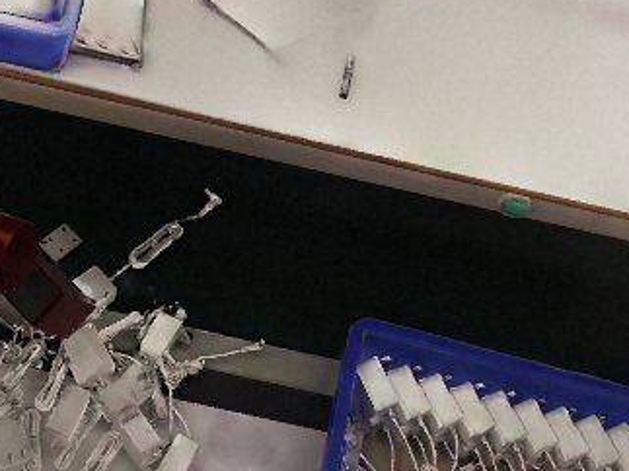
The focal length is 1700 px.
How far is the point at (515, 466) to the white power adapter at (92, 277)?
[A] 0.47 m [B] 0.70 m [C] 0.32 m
[A]
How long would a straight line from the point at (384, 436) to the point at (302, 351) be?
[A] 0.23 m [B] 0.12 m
[B]
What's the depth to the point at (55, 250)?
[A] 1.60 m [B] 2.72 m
[A]
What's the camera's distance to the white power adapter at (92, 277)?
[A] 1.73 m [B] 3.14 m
[A]
